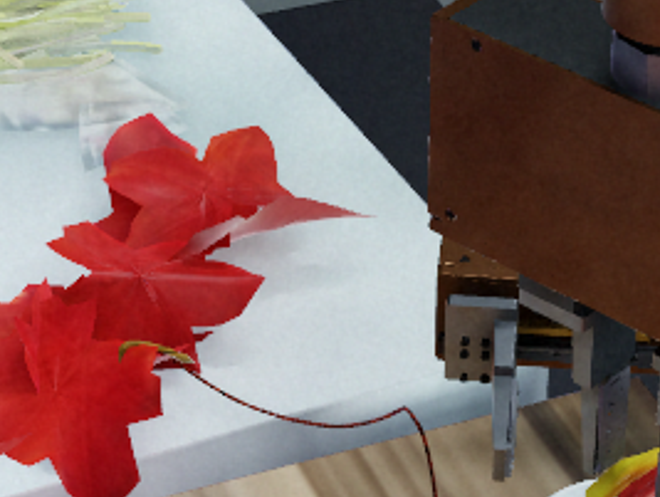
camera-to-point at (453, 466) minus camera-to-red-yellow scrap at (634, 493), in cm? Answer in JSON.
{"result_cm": 20.0}
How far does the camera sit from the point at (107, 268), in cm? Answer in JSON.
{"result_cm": 117.4}
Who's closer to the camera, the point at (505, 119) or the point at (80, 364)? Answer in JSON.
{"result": "point at (505, 119)"}
